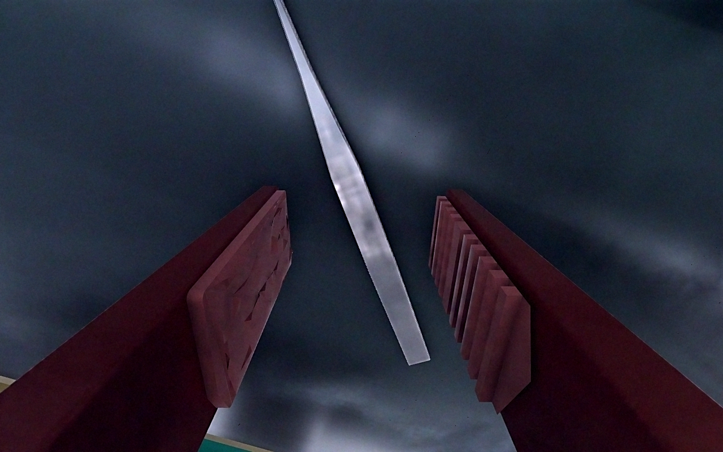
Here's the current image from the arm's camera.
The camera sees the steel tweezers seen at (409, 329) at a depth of 4.2 inches.
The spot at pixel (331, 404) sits 5.0 inches from the camera.
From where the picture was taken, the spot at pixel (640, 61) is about 2.9 inches away.
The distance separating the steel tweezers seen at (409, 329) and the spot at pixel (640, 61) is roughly 3.9 inches.
